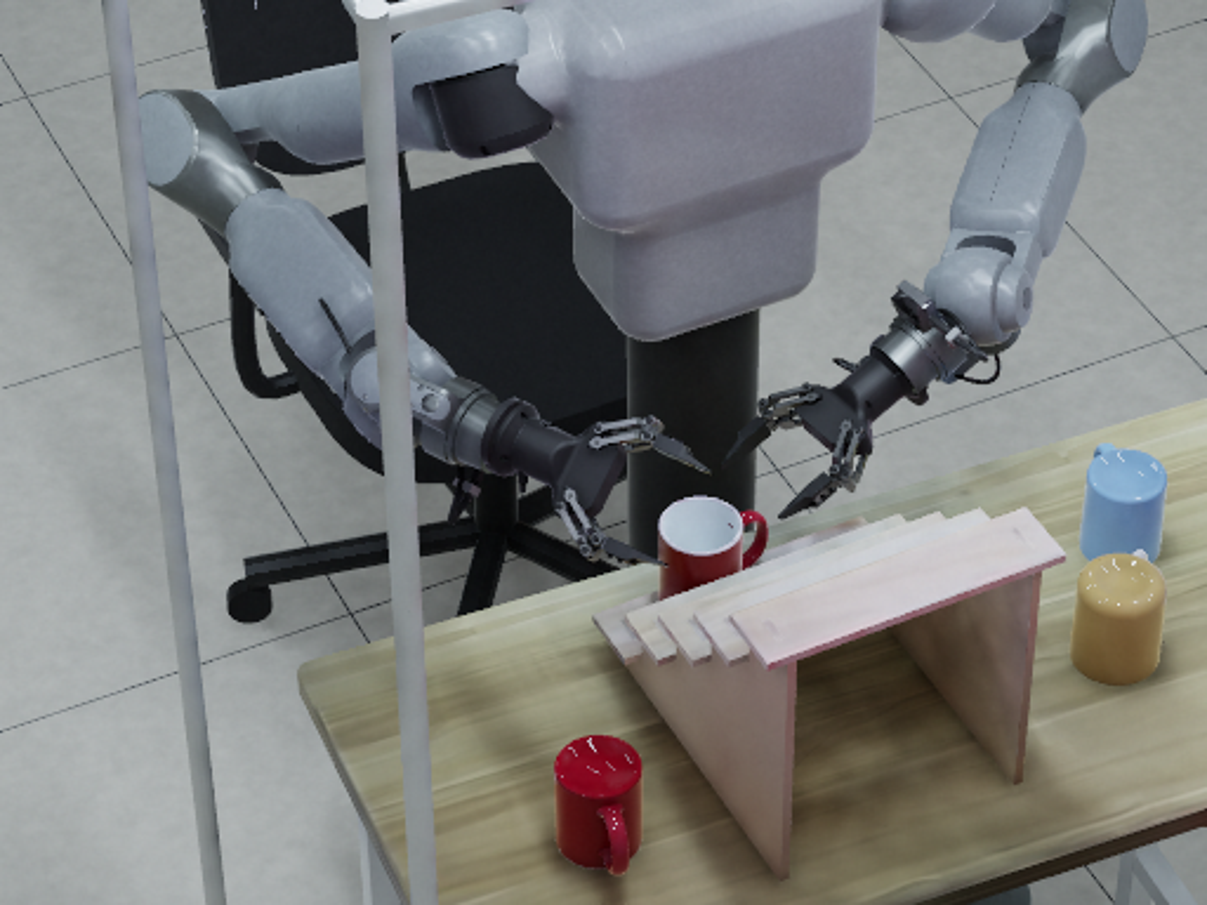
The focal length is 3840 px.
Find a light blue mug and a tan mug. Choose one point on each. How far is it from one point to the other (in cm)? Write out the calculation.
Light blue mug: at (1120, 510), depth ≈ 368.2 cm
Tan mug: at (1128, 613), depth ≈ 356.0 cm
Gap in the image plane ≈ 9.5 cm
Depth gap = 368.2 − 356.0 = 12.2 cm
Straight-line distance = √(gap in the image plane² + depth gap²) = √(9.5² + 12.2²) = 15.5 cm
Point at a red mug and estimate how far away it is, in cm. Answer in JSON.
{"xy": [689, 557], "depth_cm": 355.8}
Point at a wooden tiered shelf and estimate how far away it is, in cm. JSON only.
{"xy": [963, 623], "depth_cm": 352.0}
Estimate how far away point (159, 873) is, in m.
4.452
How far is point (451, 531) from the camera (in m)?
4.699
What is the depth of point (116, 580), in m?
4.817
